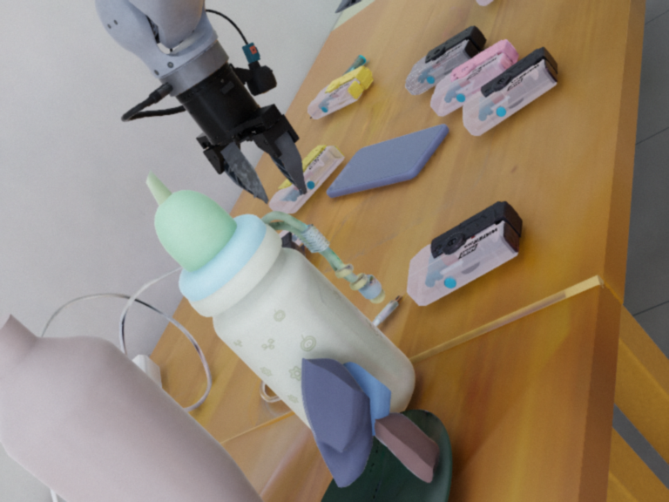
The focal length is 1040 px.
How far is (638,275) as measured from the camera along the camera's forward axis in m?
1.997

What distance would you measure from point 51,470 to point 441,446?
0.223m

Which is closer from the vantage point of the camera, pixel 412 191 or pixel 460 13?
pixel 412 191

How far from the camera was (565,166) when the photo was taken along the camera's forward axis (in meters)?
0.805

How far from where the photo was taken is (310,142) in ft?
4.422

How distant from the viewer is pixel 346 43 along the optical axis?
1.615m

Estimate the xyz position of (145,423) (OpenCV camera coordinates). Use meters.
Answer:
(-0.107, 0.098, 0.589)

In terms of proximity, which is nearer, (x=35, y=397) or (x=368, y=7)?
(x=35, y=397)

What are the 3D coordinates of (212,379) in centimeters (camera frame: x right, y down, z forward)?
(-11.7, 12.2, 98.9)

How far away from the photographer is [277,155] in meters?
1.098

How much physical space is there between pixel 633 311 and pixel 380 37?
77.4 cm

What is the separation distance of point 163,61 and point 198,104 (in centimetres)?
5.8

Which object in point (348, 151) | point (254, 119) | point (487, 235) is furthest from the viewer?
point (348, 151)

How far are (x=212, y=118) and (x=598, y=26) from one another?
0.408 metres

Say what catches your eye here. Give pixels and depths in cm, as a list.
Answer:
- mobile phone (411,152): 103.4 cm
- black water gun (487,241): 74.5 cm
- white charging cable (137,293): 90.8 cm
- cream flask (287,313): 65.3 cm

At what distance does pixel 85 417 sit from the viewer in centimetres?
57.0

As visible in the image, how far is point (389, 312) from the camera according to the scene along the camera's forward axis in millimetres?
822

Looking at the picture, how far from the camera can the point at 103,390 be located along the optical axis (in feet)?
1.892
